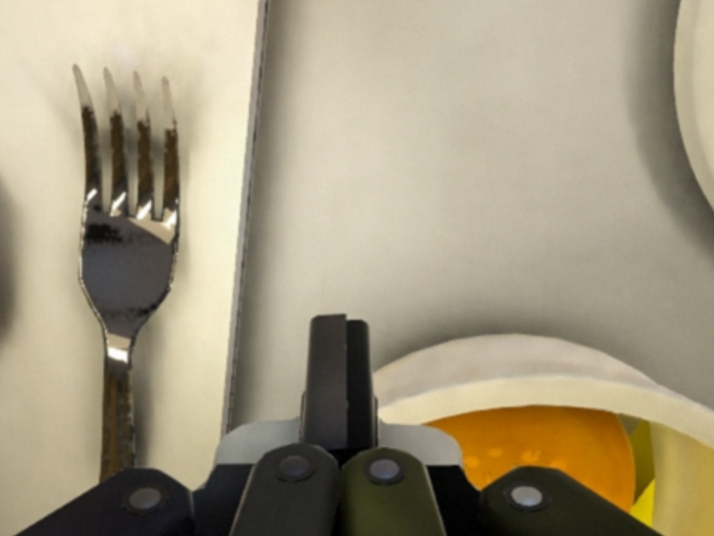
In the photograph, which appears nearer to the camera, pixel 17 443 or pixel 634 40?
pixel 634 40

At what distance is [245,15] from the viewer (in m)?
0.214

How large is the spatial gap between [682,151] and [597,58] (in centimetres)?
3.4

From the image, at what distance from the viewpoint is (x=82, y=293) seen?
0.813 ft

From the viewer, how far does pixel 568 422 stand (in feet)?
0.796

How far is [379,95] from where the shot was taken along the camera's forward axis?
0.795 ft

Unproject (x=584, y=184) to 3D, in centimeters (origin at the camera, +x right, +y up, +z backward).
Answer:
(5.8, 2.1, -25.4)

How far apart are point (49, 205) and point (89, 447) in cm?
7.3

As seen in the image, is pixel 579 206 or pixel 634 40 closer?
pixel 634 40

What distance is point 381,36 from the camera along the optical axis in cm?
23.5

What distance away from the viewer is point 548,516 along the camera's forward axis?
12.5cm

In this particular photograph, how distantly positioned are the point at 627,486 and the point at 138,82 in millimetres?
152

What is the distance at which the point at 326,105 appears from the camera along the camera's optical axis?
0.244 m

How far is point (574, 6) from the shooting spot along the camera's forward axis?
0.232 metres

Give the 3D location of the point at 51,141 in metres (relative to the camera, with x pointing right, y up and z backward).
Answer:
(-0.070, 0.029, -0.228)

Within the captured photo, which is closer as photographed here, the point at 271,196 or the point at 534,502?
the point at 534,502

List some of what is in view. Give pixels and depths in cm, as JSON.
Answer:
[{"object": "silver fork", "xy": [134, 249], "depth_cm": 23.7}]

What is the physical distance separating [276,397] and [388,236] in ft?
0.197
